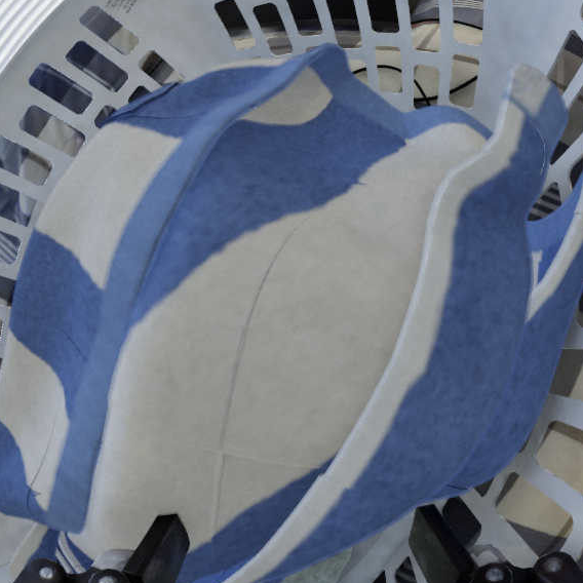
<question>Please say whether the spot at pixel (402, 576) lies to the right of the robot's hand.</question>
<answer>Yes</answer>
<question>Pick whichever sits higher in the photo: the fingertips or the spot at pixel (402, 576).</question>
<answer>The fingertips</answer>
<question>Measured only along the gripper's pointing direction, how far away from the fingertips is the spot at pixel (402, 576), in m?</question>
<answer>0.062 metres</answer>
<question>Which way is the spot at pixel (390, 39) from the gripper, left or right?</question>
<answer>Right</answer>
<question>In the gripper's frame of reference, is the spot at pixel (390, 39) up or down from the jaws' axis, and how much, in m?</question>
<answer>Up 0.292 metres</answer>
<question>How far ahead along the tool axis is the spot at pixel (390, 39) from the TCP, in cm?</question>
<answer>7.1 centimetres</answer>
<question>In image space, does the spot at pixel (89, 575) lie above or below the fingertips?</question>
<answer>Below</answer>
